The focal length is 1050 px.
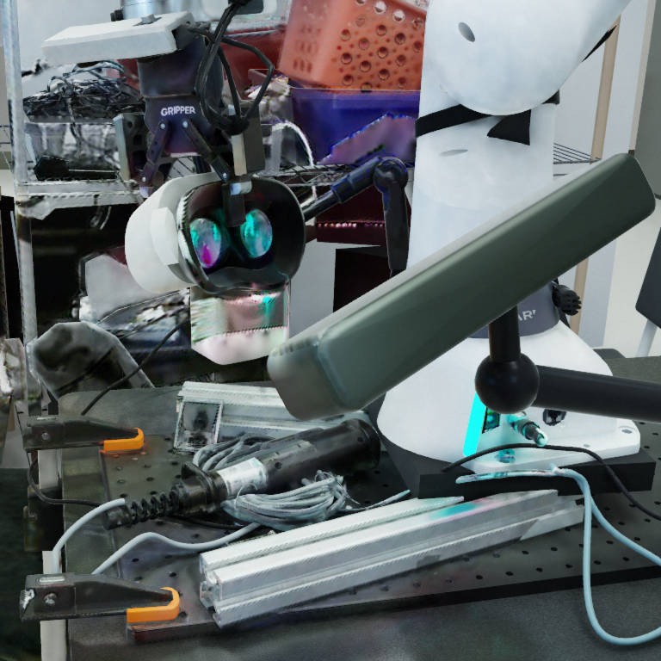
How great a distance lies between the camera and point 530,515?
0.868 m

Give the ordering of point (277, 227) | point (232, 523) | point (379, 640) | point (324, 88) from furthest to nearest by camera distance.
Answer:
point (324, 88), point (277, 227), point (232, 523), point (379, 640)

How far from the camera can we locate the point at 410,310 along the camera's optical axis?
36.1 cm

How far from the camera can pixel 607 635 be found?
0.749m

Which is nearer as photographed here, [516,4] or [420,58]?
[516,4]

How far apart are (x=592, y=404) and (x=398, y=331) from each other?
0.108 m

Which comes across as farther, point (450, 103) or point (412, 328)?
point (450, 103)

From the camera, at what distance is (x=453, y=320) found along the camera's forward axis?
1.210 ft

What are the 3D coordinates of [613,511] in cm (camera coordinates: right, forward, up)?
(24.5, 91.1, -15.7)

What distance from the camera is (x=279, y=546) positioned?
76.5cm

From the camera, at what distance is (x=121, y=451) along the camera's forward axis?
976mm

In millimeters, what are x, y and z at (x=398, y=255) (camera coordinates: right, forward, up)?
(76, 1186, 85)

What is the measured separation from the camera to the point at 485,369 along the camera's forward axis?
0.410 m

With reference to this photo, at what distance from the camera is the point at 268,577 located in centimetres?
73.8

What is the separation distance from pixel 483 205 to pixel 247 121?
0.196 m

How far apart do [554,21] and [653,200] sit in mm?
295

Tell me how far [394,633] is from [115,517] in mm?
233
